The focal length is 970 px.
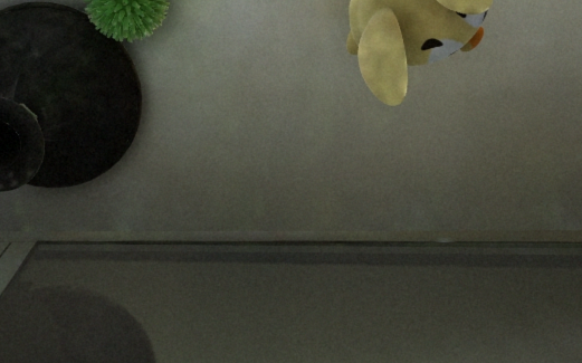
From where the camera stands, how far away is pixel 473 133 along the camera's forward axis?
19.19 inches

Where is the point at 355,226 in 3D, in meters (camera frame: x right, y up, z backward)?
(0.034, -0.023, -0.504)

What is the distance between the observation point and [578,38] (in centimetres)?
47.2

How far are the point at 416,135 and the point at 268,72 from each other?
81 millimetres

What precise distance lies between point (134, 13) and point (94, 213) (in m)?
0.118

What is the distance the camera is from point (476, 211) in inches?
19.70

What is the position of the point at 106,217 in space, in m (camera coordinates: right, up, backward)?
(-0.097, -0.019, -0.505)

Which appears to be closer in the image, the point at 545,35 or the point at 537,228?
the point at 545,35

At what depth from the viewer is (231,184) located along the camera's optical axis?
49.8 centimetres

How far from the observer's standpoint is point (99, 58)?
469mm

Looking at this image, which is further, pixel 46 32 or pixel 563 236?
pixel 563 236

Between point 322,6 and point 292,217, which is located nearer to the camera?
point 322,6

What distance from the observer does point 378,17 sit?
1.200 feet

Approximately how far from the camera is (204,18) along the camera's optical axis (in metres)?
0.472

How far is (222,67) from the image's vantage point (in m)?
0.479

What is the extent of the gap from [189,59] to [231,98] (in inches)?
1.13

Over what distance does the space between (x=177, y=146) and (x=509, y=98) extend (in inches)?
6.63
